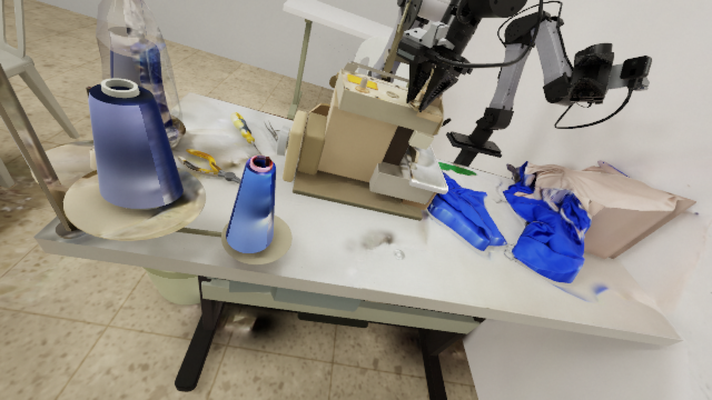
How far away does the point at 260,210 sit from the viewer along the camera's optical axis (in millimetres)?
370

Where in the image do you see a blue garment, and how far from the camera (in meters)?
(559, 247), 0.673 meters

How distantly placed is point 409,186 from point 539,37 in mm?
639

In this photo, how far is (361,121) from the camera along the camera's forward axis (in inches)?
21.61

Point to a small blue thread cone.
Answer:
(254,206)

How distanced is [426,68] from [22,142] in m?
0.547

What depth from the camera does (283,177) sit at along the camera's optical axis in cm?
60.7

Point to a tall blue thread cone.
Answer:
[131,139]

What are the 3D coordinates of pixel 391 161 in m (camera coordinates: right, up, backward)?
(0.076, 0.084, -0.622)

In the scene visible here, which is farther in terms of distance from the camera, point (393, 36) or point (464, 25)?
point (393, 36)

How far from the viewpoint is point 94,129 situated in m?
0.287

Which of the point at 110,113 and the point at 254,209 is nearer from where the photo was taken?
the point at 110,113

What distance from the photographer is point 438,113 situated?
54.5 centimetres

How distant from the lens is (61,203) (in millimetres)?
369

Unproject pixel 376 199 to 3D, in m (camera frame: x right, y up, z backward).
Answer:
(0.047, 0.001, -0.648)

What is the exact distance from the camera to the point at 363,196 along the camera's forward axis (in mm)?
642

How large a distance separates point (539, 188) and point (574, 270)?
0.800 ft

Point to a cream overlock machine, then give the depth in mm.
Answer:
(365, 116), 538 mm

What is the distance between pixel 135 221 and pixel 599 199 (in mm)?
964

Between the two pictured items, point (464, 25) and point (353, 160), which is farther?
point (353, 160)

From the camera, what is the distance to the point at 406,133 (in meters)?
0.576
